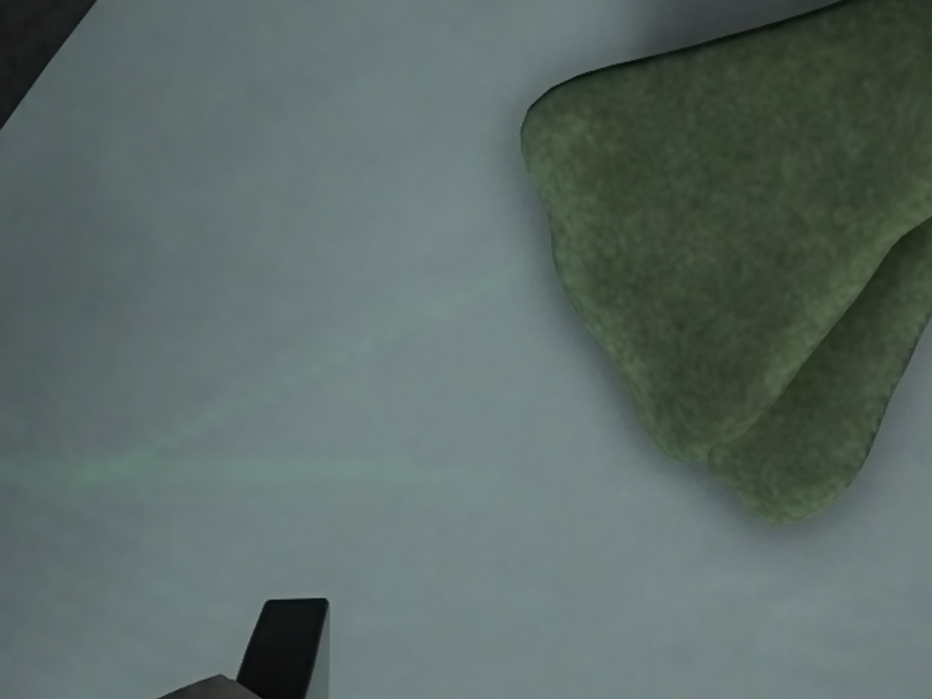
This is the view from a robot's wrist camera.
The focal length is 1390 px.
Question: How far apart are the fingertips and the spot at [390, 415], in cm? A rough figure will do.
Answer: 10 cm

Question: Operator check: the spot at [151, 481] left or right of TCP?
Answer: Left

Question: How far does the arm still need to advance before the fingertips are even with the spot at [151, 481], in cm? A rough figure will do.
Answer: 8 cm

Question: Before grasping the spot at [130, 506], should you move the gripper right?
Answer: No

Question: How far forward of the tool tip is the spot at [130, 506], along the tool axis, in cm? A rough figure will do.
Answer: 8 cm

